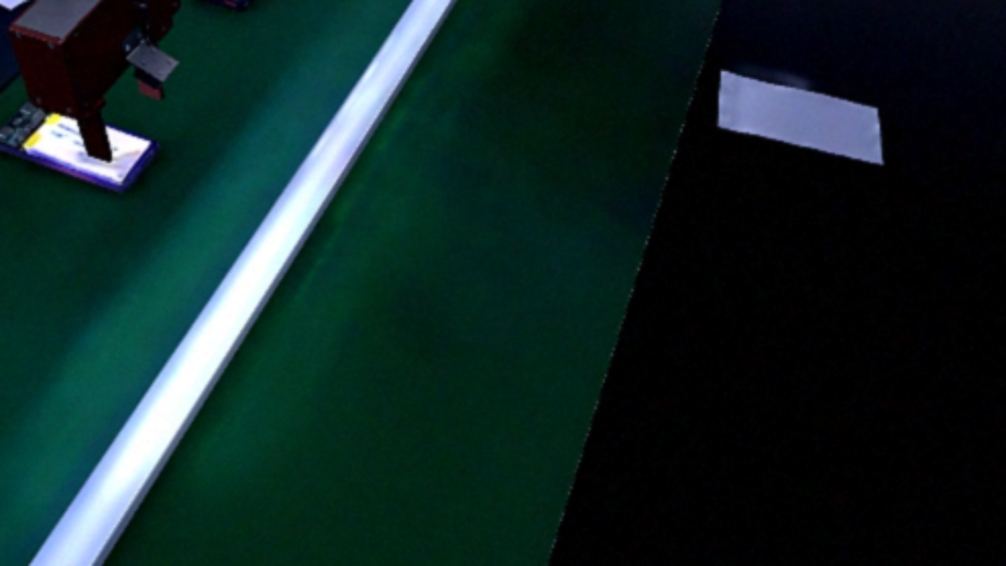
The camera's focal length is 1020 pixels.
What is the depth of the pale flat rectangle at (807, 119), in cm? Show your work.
True size ≈ 18.6 cm
Edges: (718, 98), (879, 136)
Size in pixels = √((879 - 718)² + (136 - 98)²) = 165 px
Distance from the camera = focal length · true size / size in pixels = 1020 · 18.6 / 165 = 115.0 cm
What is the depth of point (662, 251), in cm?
99.9
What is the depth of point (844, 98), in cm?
119.6
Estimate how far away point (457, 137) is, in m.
1.070
